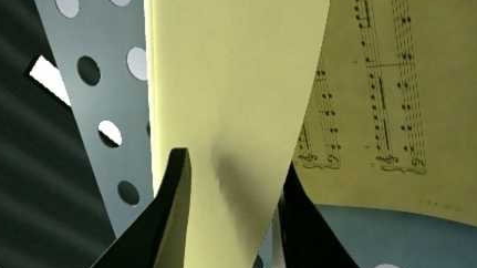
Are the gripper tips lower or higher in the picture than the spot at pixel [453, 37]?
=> lower
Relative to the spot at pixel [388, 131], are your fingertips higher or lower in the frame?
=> lower
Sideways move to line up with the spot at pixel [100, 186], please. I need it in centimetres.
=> left by 10.0 centimeters
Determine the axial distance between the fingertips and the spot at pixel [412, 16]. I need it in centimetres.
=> 4.9 centimeters
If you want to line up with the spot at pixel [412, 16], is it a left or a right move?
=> right
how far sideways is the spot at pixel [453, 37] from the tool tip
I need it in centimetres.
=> right by 8.3 centimeters
